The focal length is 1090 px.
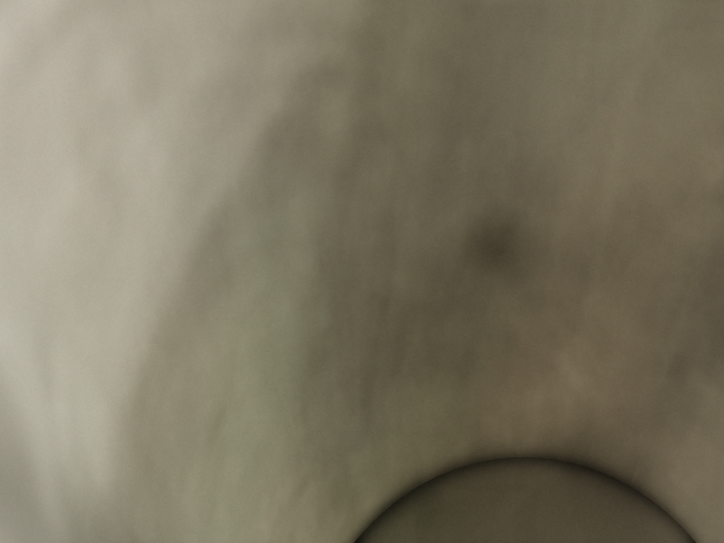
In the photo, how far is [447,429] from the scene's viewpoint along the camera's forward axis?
142 mm

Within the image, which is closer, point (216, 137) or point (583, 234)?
point (216, 137)

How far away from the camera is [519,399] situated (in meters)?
0.140

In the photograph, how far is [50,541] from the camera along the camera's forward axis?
0.069 meters

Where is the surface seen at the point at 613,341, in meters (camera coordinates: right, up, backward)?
(0.030, -0.008, -0.128)

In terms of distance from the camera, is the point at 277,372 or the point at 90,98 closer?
the point at 90,98

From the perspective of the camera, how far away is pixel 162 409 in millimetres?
93

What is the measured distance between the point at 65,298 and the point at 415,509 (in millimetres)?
80

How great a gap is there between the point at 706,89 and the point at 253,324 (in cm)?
4.8

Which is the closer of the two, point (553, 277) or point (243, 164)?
point (243, 164)

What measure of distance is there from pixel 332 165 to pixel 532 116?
2.1 cm

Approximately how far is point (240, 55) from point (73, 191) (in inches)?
0.79

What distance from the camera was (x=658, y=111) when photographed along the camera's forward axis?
0.104 m

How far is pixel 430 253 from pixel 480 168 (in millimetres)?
12

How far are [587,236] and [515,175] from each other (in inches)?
0.46

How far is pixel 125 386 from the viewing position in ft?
0.283

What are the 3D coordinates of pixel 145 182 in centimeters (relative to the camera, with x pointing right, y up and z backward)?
(-1.7, 0.7, -8.5)

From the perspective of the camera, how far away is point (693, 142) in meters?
0.104

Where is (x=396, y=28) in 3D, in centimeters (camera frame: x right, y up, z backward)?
(0.3, 2.2, -9.8)

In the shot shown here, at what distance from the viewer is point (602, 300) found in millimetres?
124

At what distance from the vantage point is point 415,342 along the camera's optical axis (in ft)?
0.419
